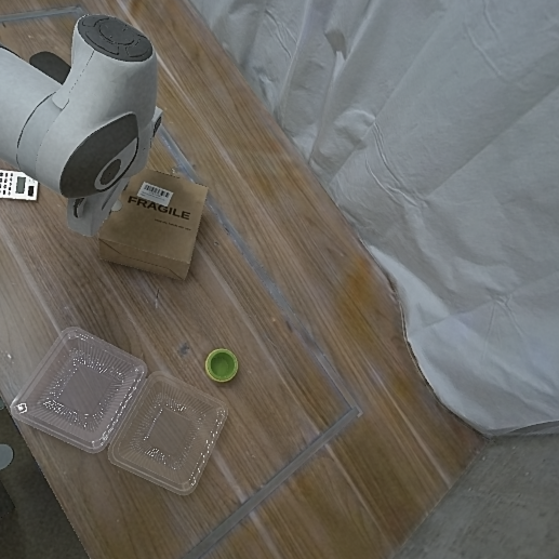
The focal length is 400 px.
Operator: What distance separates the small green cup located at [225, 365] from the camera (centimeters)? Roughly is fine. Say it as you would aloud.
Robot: Seventy-one centimetres.
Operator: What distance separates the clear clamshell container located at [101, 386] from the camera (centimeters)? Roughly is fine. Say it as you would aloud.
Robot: Sixty-three centimetres.
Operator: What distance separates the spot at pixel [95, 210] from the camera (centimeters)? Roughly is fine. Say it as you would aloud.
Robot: Fifty-one centimetres.
